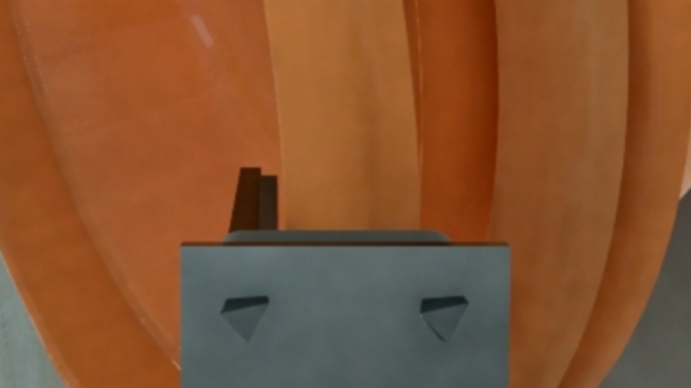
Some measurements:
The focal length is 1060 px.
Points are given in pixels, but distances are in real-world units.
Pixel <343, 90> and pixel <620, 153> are 6.2 centimeters apart.
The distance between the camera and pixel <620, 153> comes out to 19.4 centimeters.
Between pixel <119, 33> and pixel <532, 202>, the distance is 25.0 centimeters.
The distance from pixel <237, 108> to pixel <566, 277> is 22.9 centimeters.
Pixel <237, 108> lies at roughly 41.3 centimeters from the camera.
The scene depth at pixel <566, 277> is 20.5 centimeters.
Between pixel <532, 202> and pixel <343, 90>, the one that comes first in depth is pixel <343, 90>.
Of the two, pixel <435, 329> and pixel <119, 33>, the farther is pixel <119, 33>.
